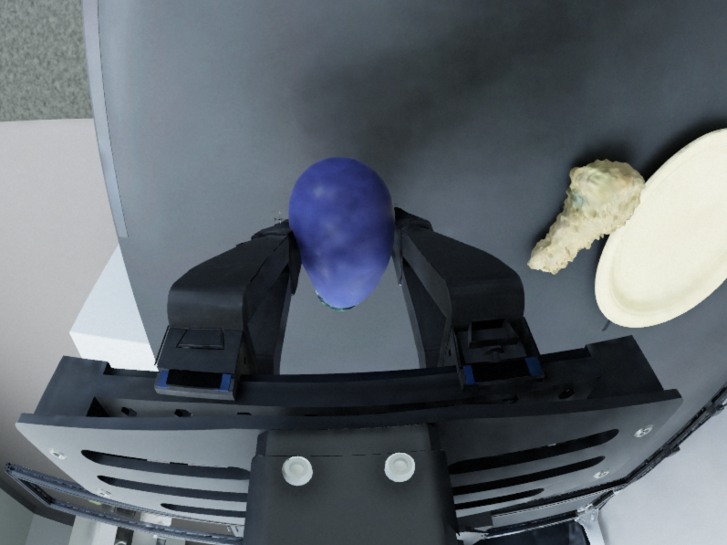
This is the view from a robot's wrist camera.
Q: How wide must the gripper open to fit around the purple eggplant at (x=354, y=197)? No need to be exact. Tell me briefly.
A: Approximately 4 cm.
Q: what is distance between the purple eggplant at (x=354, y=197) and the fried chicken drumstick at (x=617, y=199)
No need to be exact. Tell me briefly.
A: Roughly 15 cm.
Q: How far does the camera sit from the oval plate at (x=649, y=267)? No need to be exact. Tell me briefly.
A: Looks like 27 cm.
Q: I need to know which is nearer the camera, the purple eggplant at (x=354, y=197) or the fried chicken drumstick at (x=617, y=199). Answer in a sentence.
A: The purple eggplant is the nearer one.
